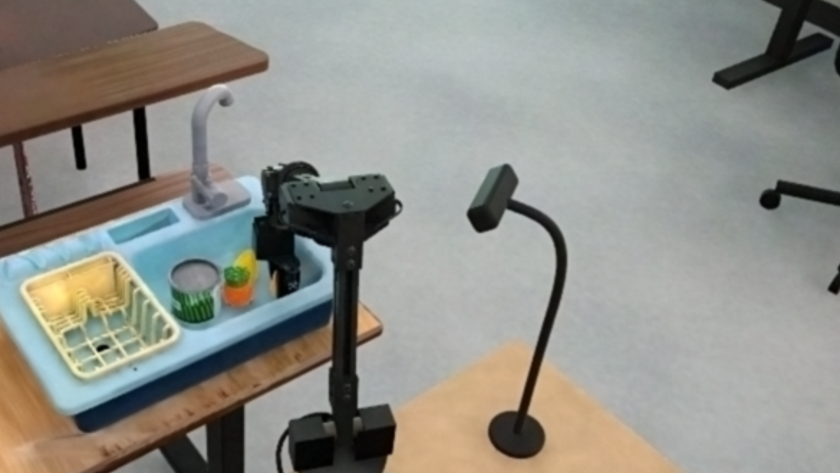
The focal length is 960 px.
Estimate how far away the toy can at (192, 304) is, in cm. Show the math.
True size ≈ 6.0 cm
Opposite edges: (171, 305), (219, 303)
Size in pixels = √((219 − 171)² + (305 − 303)²) = 48 px
Distance from the camera = focal length × true size / size in pixels = 960 × 6.0 / 48 = 120.0 cm
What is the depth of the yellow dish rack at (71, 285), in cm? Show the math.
True size ≈ 13.4 cm
Opposite edges: (51, 344), (143, 283)
Size in pixels = √((143 − 51)² + (344 − 283)²) = 110 px
Distance from the camera = focal length × true size / size in pixels = 960 × 13.4 / 110 = 116.9 cm
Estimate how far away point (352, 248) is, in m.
0.86
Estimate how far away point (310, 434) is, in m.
0.97
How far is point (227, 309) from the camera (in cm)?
122.9
